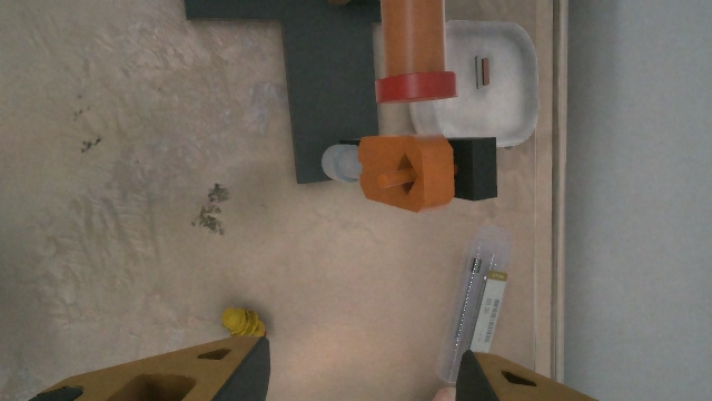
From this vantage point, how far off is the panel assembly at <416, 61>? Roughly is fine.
12 centimetres
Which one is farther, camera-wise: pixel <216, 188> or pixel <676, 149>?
pixel <676, 149>
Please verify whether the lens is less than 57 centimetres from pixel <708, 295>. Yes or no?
yes
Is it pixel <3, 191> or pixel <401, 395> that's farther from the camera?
pixel <401, 395>
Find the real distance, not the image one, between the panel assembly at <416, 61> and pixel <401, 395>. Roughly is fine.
29 centimetres
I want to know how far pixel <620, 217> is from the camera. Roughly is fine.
39 centimetres
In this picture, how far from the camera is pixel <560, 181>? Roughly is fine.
41 centimetres
